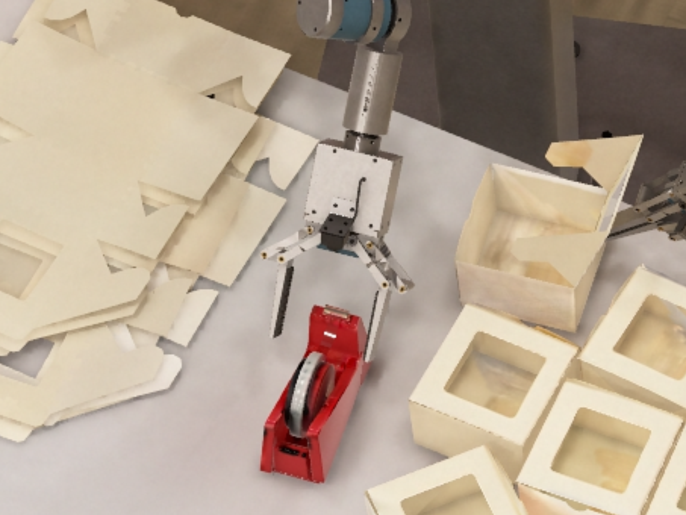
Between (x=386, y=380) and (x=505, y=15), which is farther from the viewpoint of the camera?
(x=505, y=15)

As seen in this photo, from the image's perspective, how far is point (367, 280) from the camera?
4661 millimetres

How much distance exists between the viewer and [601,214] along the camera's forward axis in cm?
457.9

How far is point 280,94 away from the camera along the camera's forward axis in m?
4.803

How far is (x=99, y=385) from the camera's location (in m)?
4.598

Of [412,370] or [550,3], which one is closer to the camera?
[412,370]

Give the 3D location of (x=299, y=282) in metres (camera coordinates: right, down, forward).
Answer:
(-0.047, 0.026, 4.666)

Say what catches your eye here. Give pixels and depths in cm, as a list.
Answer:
- tape roll (302, 397): 446.0 cm
- cream box blank (91, 112): 478.0 cm
- loose box blank (35, 374): 461.2 cm

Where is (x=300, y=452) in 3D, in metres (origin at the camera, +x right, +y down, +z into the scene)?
(-0.043, 0.199, 4.493)

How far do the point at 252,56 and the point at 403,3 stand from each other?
0.422 m

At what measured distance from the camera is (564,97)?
5116 millimetres

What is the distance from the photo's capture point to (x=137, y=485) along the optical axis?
4543 millimetres

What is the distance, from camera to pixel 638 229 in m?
4.545

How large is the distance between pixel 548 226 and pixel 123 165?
46.4 cm

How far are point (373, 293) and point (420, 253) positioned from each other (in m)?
0.069

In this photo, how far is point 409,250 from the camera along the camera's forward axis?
15.348ft

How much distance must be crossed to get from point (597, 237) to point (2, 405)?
2.148 ft
